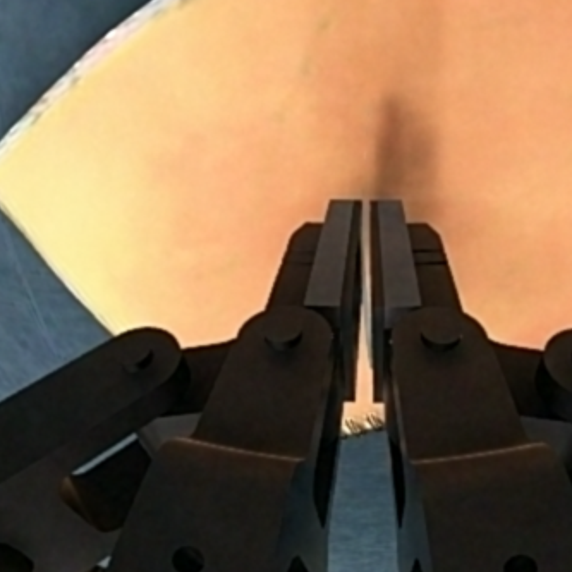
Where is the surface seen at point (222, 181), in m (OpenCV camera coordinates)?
(-0.016, -0.025, 0.102)

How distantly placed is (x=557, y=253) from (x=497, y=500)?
0.096 meters

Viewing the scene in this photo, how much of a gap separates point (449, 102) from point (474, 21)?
0.019 meters

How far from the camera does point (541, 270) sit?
0.334 feet

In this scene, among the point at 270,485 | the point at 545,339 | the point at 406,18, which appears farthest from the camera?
the point at 545,339

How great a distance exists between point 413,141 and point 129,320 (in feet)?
0.351

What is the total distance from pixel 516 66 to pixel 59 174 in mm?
122

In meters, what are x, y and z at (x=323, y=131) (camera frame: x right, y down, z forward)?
(0.008, -0.035, 0.090)

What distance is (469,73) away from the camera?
0.076 m

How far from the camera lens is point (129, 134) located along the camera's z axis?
96mm

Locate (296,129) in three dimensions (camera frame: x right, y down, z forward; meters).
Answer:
(0.002, -0.035, 0.091)

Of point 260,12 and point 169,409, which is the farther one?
point 260,12

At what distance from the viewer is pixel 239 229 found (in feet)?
0.359

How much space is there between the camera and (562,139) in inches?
3.13

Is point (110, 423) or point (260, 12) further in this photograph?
point (260, 12)

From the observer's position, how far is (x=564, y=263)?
3.91 inches

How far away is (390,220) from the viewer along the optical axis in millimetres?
74

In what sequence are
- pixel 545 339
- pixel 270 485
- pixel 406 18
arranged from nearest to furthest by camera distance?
pixel 270 485, pixel 406 18, pixel 545 339

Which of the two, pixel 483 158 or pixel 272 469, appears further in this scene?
pixel 483 158

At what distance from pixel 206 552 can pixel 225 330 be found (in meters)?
0.107

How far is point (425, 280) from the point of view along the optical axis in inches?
2.57

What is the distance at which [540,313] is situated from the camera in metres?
0.110
